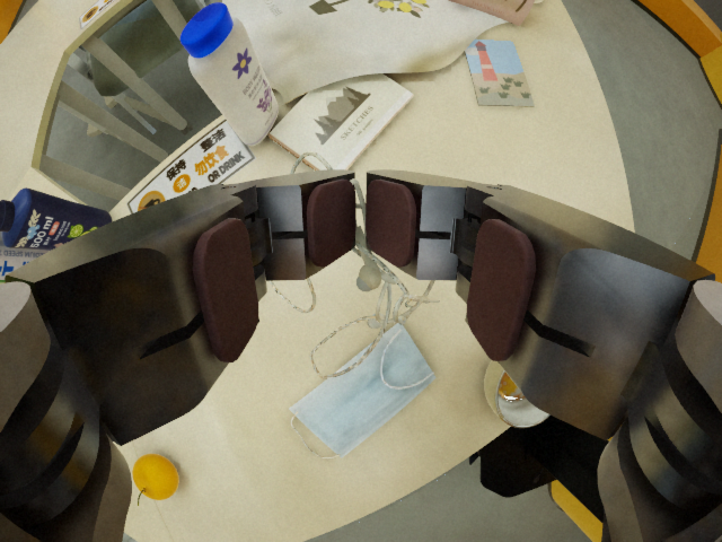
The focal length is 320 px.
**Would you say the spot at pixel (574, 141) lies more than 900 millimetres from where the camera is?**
no

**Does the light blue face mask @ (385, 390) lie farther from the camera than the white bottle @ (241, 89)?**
yes

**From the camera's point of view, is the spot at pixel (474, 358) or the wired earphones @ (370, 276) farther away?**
spot at pixel (474, 358)

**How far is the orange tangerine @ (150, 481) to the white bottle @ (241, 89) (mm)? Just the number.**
514

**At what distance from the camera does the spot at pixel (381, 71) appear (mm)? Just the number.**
362

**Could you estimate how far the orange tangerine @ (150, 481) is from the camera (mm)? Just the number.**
307

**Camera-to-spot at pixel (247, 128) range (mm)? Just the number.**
328

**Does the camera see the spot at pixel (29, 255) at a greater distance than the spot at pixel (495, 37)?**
no

